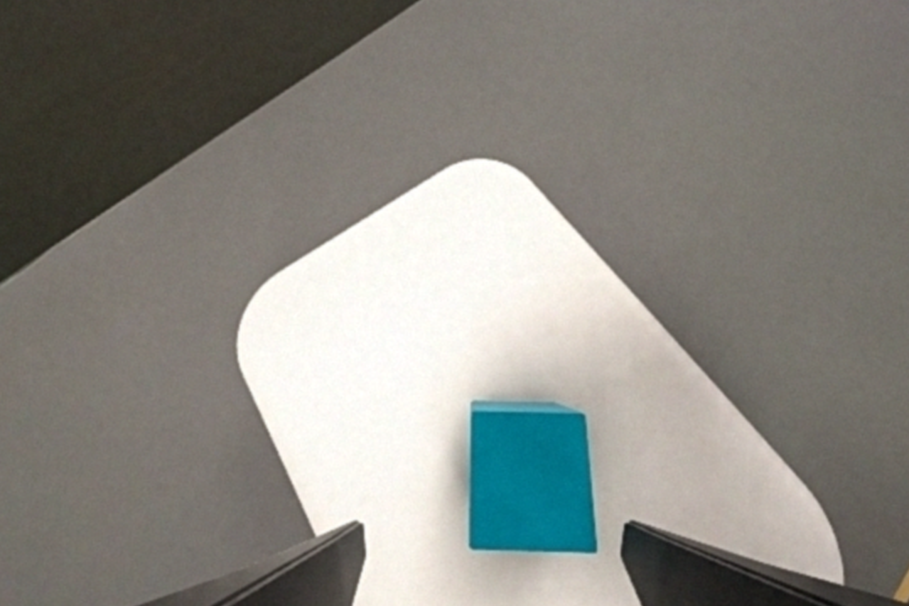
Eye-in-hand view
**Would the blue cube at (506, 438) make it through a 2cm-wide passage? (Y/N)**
N.

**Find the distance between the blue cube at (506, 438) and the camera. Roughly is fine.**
I'd estimate 11cm.

